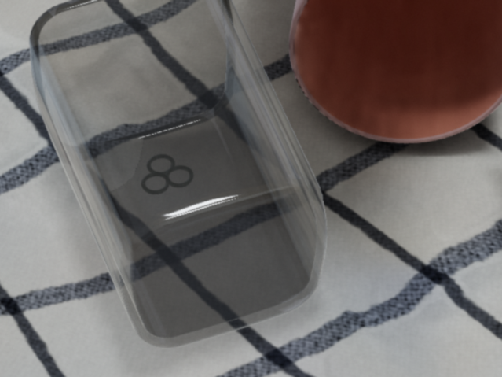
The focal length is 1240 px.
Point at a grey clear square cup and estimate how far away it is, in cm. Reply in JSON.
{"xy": [159, 197], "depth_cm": 31.9}
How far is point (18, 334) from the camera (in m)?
0.364
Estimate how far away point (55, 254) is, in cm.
38.4
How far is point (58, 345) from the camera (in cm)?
36.1
